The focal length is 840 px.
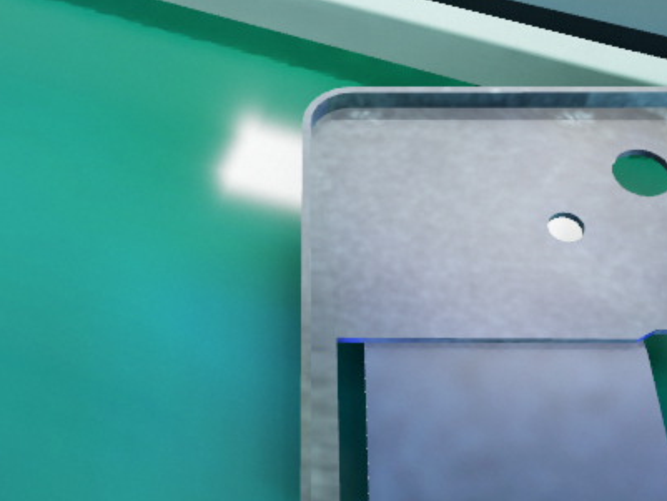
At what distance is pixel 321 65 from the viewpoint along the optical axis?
0.650 ft

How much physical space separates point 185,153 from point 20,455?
0.237ft

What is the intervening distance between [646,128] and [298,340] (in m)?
0.074

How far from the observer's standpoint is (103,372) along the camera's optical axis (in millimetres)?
152

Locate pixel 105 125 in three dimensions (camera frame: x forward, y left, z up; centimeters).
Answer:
(18.7, 5.0, 2.7)

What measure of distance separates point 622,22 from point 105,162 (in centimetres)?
11.4

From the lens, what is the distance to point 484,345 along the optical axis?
132 mm

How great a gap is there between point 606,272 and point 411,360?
0.036m

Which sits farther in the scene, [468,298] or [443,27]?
[443,27]

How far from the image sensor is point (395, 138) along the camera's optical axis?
15.4 cm

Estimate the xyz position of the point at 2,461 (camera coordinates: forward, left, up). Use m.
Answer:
(0.142, 0.057, -0.036)

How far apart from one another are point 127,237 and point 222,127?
0.113 ft

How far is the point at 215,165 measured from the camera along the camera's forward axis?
18.1 cm

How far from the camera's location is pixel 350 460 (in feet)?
0.468

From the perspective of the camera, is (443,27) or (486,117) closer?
(486,117)

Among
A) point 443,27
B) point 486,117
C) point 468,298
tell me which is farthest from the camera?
point 443,27

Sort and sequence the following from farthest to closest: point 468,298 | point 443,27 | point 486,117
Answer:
1. point 443,27
2. point 486,117
3. point 468,298

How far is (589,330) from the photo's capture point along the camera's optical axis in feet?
0.433

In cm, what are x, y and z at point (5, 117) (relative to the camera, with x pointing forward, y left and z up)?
(18.8, 7.3, 2.9)

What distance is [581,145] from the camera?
0.505ft

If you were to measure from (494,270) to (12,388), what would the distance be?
88 millimetres

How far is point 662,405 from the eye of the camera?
0.491 feet
